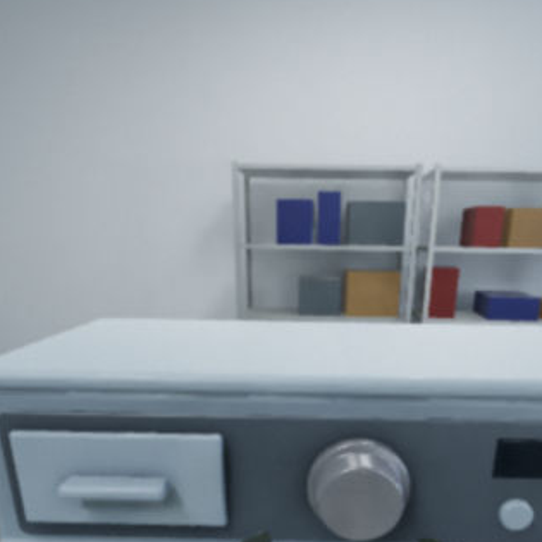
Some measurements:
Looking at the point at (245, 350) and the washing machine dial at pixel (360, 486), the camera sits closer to the washing machine dial at pixel (360, 486).
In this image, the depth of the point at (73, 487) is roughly 193 mm.
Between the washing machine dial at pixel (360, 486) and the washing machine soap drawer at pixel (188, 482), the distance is 83 mm.
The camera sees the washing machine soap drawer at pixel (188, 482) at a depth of 198 mm.
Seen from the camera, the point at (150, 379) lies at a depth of 202 mm.
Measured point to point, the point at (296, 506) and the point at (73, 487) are 105 mm apart.
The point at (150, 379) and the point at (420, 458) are 133 mm apart.
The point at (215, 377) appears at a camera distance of 200 mm.
